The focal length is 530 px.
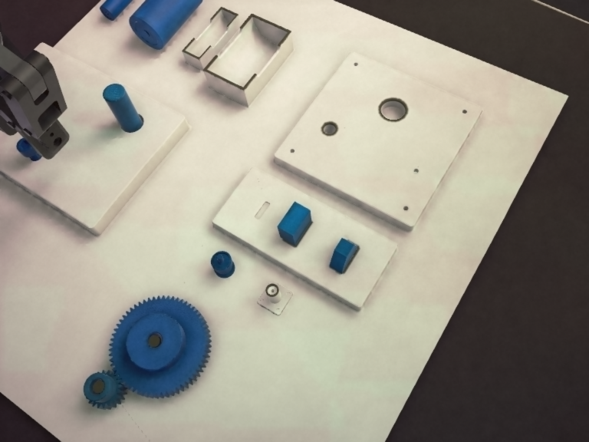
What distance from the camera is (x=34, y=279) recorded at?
0.359 m

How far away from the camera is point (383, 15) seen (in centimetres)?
44.6

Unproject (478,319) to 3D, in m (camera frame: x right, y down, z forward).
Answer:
(0.116, 0.062, 0.333)

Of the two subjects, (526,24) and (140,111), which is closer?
(140,111)

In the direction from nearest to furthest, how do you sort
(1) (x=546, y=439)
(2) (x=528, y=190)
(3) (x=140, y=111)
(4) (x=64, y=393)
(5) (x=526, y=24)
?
(1) (x=546, y=439) < (4) (x=64, y=393) < (2) (x=528, y=190) < (3) (x=140, y=111) < (5) (x=526, y=24)

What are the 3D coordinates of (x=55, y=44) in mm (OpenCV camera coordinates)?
(-207, -153, 458)

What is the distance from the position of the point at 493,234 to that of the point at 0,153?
1.163ft

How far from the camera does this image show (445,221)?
14.01 inches

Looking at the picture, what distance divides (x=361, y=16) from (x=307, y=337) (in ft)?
0.885

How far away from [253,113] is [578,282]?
0.255m

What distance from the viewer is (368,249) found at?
342 millimetres

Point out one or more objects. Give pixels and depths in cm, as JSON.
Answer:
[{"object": "small blue stepped cylinder", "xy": [225, 260], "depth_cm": 34.0}, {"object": "small blue gear", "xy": [116, 392], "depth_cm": 31.3}, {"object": "large blue round gear", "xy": [131, 352], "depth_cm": 31.2}, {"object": "blue small block", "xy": [303, 219], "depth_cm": 33.5}]

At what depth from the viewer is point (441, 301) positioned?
0.333 meters

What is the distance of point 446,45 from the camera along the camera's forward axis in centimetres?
42.8

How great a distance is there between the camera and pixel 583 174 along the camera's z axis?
14.60 inches

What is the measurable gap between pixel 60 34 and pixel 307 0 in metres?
0.218

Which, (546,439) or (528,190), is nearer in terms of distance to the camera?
(546,439)

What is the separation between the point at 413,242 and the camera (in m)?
0.351
